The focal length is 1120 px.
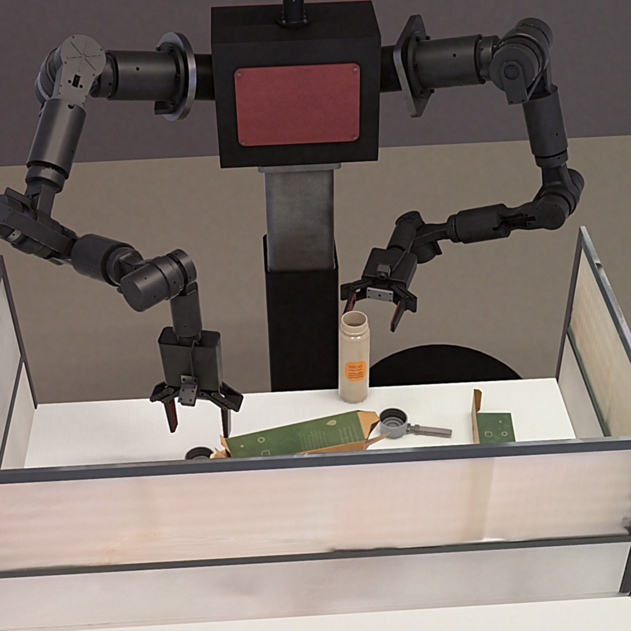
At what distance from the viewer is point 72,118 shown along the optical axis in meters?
1.929

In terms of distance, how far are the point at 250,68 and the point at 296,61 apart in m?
0.085

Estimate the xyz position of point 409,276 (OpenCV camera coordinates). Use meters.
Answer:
(0.189, -0.079, 2.253)

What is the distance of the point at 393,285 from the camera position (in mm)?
2221

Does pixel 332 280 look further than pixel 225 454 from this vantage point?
Yes

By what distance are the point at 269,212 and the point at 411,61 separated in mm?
428

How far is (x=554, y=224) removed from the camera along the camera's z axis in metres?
2.252

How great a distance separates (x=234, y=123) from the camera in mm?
2158

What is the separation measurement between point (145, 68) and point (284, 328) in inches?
26.76

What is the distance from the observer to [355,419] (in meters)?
1.744

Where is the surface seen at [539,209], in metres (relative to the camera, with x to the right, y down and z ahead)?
(0.448, -0.212, 2.249)

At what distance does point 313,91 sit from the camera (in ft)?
6.962

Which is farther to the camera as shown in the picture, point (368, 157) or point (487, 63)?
point (368, 157)

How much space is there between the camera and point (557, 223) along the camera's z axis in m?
2.247

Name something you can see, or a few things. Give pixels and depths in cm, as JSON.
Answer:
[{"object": "grey lid", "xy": [398, 427], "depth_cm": 203.9}, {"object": "beige bottle", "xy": [357, 376], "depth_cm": 208.8}]

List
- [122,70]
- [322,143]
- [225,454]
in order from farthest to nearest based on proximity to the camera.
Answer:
[322,143] → [122,70] → [225,454]

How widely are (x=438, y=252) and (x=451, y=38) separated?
49.7 cm

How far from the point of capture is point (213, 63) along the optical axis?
6.809ft
